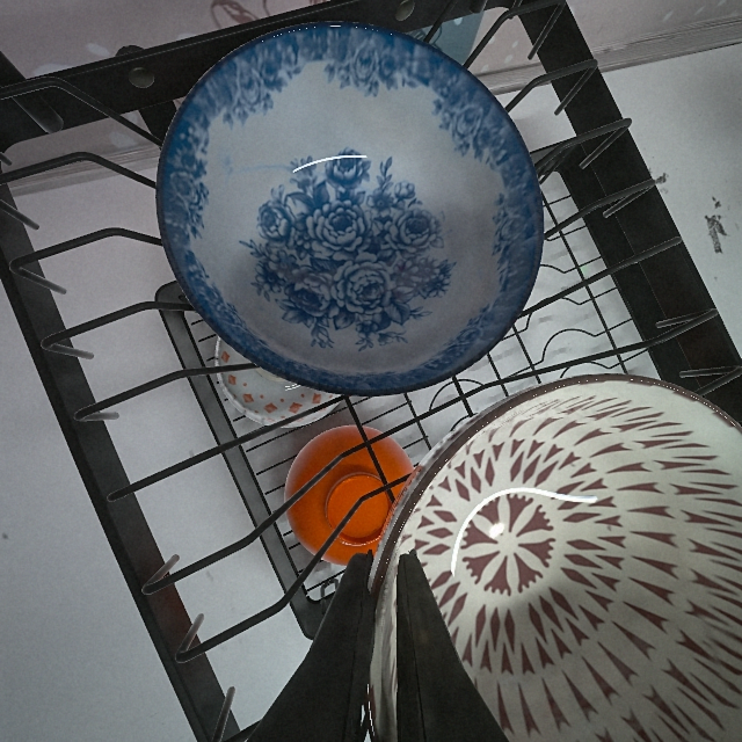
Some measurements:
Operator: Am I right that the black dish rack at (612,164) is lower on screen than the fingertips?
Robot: No
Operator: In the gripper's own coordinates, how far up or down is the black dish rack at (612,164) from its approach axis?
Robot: Up: 9.6 centimetres
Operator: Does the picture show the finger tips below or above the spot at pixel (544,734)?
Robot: Above
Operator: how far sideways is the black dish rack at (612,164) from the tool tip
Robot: Right: 8.4 centimetres
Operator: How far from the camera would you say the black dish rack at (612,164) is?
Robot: 14.5 centimetres
